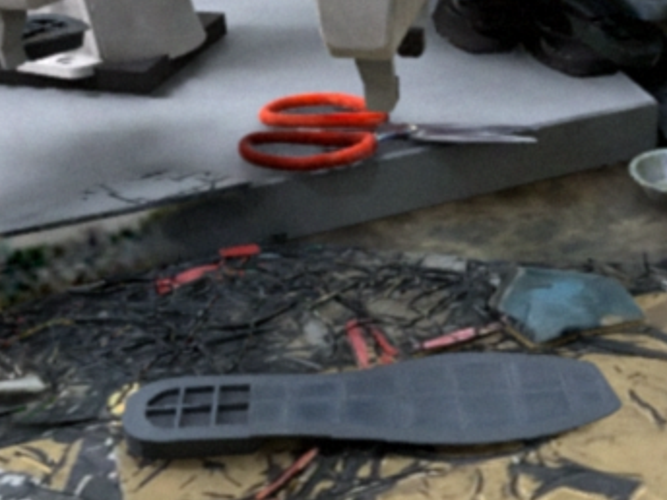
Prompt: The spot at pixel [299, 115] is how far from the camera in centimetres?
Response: ~92.5 cm

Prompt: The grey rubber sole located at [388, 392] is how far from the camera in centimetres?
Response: ~67.9 cm

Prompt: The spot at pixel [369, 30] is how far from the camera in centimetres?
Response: ~58.5 cm

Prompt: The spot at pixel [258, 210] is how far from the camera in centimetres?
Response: ~86.2 cm

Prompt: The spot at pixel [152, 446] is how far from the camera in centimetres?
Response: ~65.2 cm

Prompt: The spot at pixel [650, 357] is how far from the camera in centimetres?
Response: ~69.9 cm

